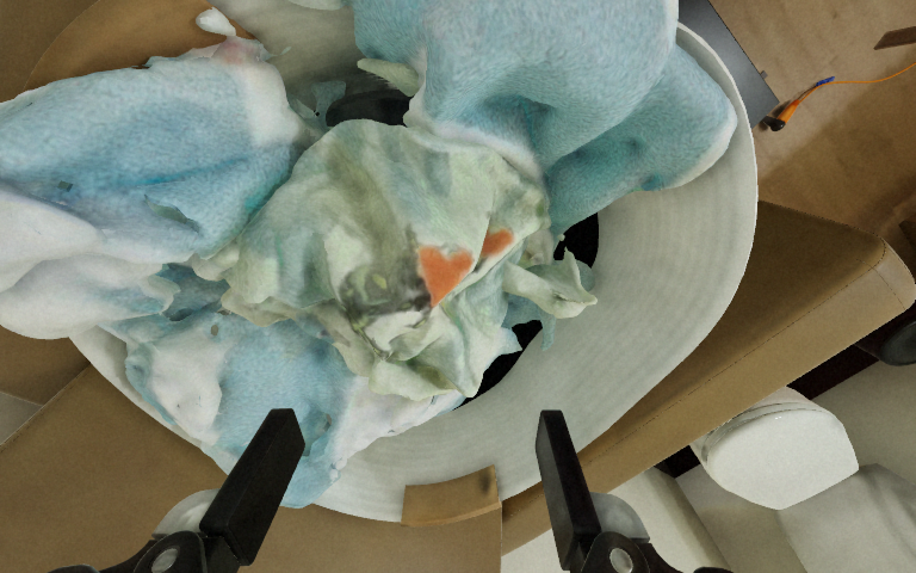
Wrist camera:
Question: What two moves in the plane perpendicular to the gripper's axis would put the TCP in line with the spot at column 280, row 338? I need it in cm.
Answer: Left by 11.1 centimetres / down by 4.1 centimetres.

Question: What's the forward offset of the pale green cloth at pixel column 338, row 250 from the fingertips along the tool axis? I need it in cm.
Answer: 5.4 centimetres.

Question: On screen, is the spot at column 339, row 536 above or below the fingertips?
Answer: Below.

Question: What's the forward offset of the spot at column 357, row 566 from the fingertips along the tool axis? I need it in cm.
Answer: 7.0 centimetres.

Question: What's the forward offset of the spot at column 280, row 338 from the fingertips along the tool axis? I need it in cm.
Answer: 9.0 centimetres.

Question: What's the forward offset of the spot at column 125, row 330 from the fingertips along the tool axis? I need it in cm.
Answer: 6.8 centimetres.

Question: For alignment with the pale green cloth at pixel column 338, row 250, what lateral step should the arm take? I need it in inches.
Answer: Left by 1.7 inches.

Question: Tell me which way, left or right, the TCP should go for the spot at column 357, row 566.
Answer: Left.

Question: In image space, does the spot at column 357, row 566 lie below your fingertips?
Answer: Yes.

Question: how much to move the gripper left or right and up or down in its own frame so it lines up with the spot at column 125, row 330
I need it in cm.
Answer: Left by 18.9 centimetres / down by 1.8 centimetres.

